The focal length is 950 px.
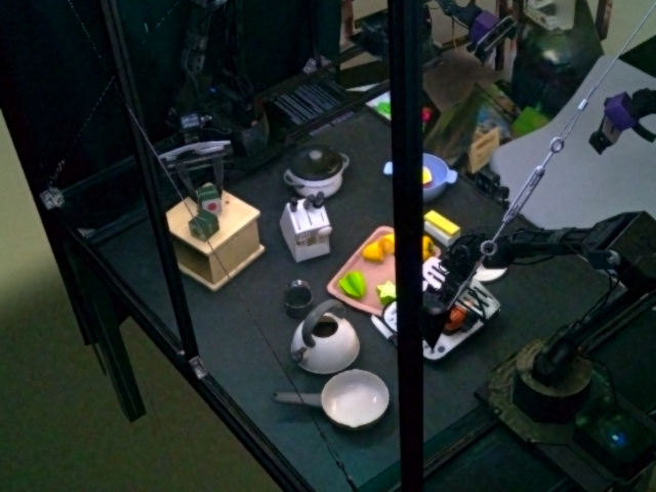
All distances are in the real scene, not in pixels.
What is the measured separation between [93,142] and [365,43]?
2.455 ft

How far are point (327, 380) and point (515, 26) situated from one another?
0.936 m

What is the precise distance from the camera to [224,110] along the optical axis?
6.953ft

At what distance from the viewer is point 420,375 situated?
1030 millimetres

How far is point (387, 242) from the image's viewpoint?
1.917 metres

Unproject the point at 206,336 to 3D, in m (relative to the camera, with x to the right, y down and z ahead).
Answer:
(-0.230, 0.172, 1.808)

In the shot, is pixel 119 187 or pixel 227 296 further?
pixel 119 187

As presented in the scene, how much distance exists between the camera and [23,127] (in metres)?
1.944

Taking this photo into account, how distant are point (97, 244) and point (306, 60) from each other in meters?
0.751

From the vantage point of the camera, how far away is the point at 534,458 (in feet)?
5.197

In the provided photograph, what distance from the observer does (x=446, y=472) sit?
5.168ft

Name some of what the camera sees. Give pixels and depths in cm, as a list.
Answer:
- black pot lid [322,167]: 202.8 cm
- white pot [332,186]: 205.1 cm
- white knife block [312,221]: 185.5 cm
- white kettle [312,349]: 169.9 cm
- green half star fruit [357,284]: 183.5 cm
- white frying pan [365,400]: 168.2 cm

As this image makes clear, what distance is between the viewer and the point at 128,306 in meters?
1.875

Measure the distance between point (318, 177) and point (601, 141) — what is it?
0.579m

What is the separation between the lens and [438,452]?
5.258ft

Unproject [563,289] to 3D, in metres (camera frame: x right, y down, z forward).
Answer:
(0.455, 0.084, 1.844)

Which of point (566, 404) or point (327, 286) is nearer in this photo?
point (566, 404)

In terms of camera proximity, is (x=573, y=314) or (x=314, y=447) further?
(x=573, y=314)
